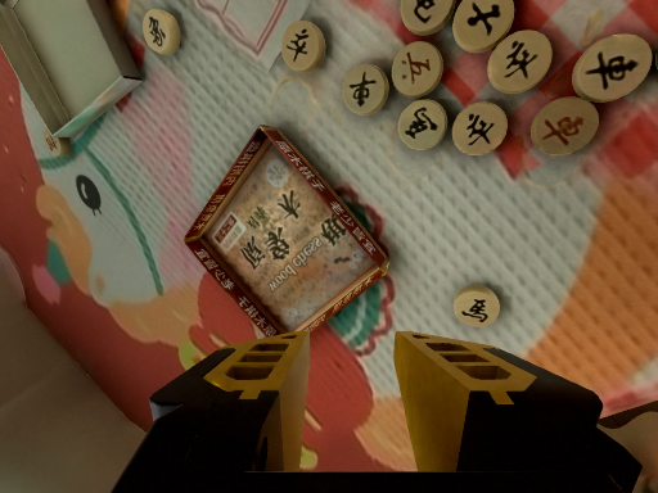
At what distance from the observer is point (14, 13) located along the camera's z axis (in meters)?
0.28

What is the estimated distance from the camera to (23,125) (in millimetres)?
332

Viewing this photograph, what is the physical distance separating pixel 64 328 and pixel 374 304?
46.8cm

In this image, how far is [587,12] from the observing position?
0.468 ft

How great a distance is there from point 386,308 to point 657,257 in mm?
150

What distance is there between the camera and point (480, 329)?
0.21 m

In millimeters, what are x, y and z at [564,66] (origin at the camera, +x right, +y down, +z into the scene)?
(112, -86, 152)

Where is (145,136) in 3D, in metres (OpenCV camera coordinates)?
(-0.155, -0.093, 0.271)

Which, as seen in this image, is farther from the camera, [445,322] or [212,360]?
[445,322]

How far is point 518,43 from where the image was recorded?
0.15 meters

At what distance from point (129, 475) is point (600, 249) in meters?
0.22

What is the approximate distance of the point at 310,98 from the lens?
8.06 inches

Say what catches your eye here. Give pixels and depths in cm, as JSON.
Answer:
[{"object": "black soldier", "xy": [515, 59], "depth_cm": 15.0}, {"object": "red brown printed box", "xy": [305, 244], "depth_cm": 24.3}, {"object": "black advisor", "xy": [472, 21], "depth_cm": 15.1}, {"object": "red chariot", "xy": [571, 126], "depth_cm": 15.0}]

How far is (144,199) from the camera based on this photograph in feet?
0.98

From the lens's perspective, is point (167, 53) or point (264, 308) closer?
point (167, 53)

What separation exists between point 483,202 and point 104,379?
0.54 metres

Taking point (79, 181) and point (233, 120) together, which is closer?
point (233, 120)

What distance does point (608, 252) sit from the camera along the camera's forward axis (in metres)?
0.17
